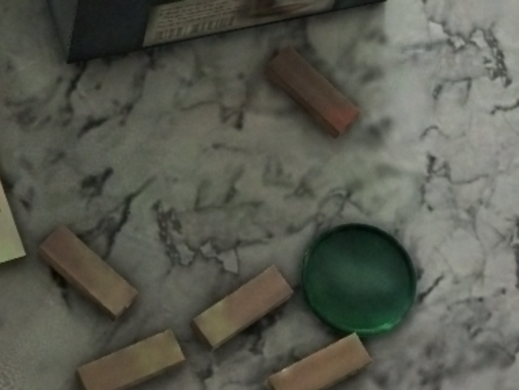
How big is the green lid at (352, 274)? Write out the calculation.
True span ≈ 8.7 cm
Edges: (316, 238), (400, 321)
Apparent span = sqrt((400 - 316)^2 + (321 - 238)^2) = 118 px
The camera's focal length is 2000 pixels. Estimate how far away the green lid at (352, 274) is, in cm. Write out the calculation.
Distance from the camera = focal length * true span / apparent span = 2000 * 8.7 / 118 = 147.5 cm
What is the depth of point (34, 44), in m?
1.495
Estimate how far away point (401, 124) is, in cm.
152.2
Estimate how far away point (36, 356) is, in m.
1.419
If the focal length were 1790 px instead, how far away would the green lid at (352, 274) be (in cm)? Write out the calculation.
Distance from the camera = focal length * true span / apparent span = 1790 * 8.7 / 118 = 132.0 cm
